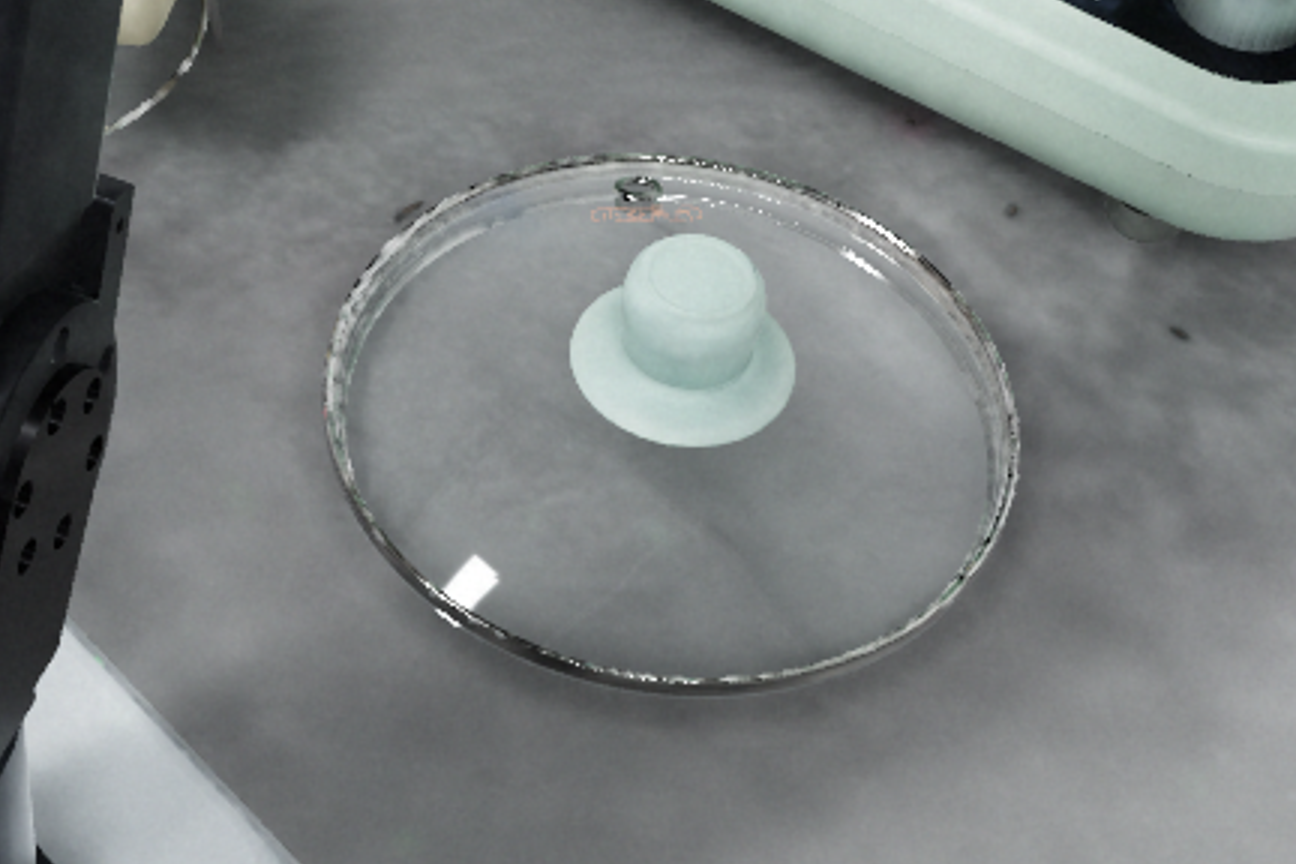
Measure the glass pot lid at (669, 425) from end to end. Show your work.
Real size ~ 15.5 cm
Edge pixels: (330, 341), (1010, 511)
Apparent size = sqrt((1010 - 330)**2 + (511 - 341)**2) = 701 px
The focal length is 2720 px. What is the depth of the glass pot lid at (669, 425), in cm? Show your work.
Distance = focal length * real size / apparent size = 2720 * 15.5 / 701 = 60.1 cm
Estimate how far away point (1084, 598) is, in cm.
60.1
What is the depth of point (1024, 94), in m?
0.631
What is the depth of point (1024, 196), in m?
0.673
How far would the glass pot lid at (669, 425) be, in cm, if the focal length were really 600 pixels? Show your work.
Distance = focal length * real size / apparent size = 600 * 15.5 / 701 = 13.3 cm
